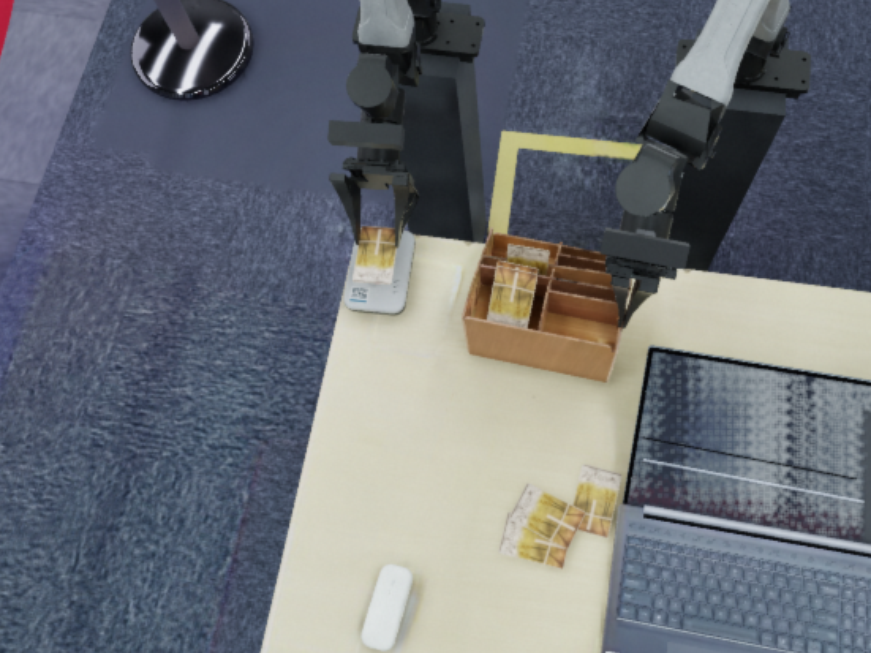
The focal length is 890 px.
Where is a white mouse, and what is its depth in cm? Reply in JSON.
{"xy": [384, 625], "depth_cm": 108.4}
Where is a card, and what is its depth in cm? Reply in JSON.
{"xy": [598, 505], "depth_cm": 115.4}
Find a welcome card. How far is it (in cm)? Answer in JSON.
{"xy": [380, 271], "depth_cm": 121.0}
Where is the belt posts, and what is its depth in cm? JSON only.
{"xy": [185, 67], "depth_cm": 227.2}
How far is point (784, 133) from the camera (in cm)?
220.1
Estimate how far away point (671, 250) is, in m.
0.928
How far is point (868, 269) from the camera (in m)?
2.070
